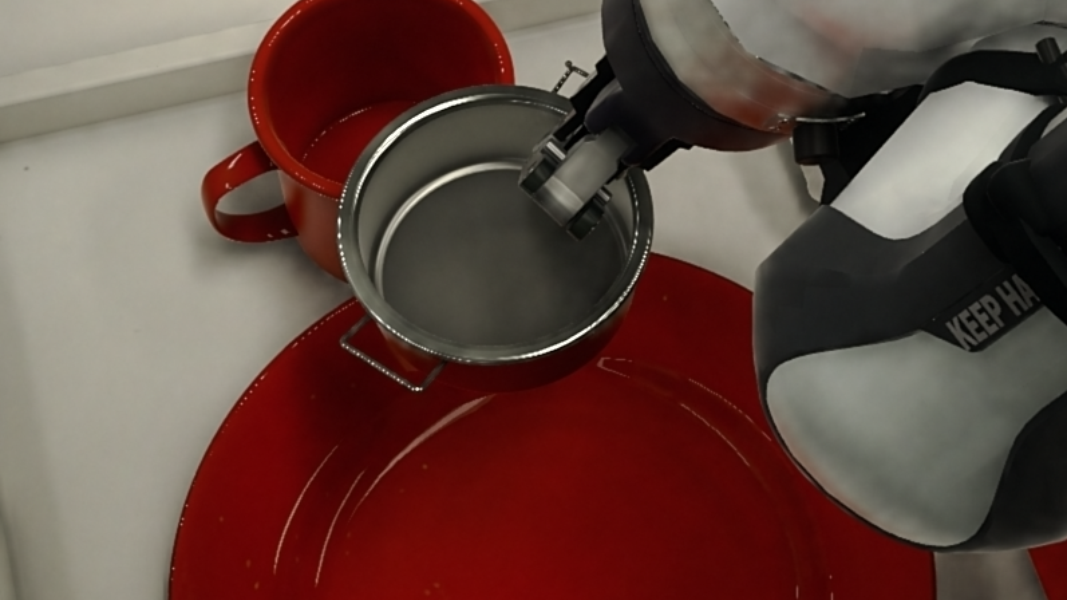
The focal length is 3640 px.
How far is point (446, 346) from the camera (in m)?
1.122
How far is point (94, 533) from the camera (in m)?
1.256
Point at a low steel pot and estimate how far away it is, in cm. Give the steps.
Location: (400, 214)
Opposite edges: (449, 92), (527, 389)
Size in pixels = √((527 − 449)² + (389 − 92)²) = 307 px
Physical size ≈ 9.9 cm
Distance = focal length × physical size / size in pixels = 3640 × 9.9 / 307 = 117.4 cm
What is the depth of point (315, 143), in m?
1.328
